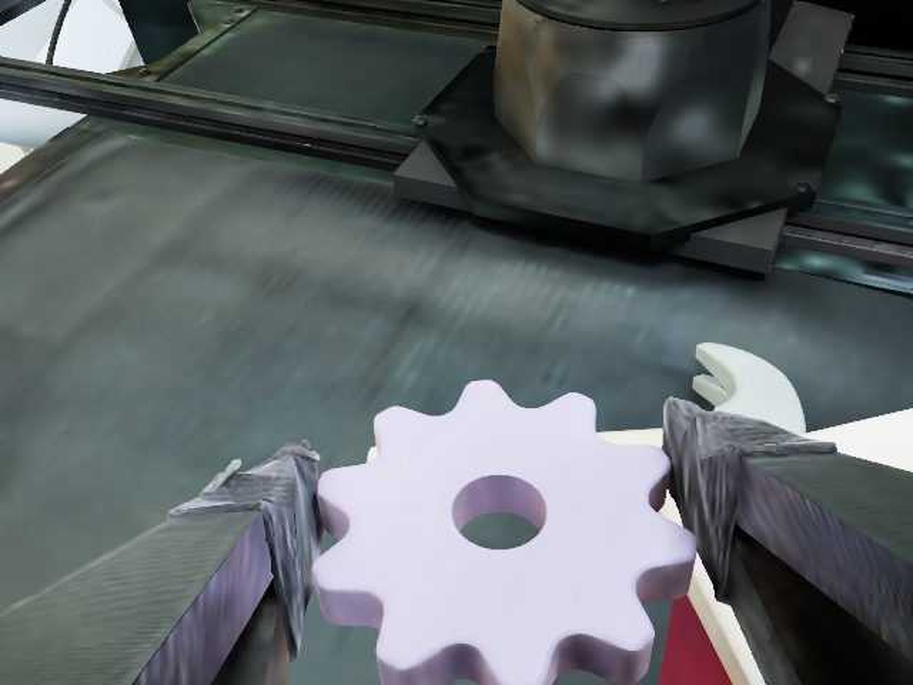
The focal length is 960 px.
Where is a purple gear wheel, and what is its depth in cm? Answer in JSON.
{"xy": [492, 595], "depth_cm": 12.3}
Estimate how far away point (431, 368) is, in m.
0.402
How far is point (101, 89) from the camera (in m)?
0.574
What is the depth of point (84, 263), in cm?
47.3
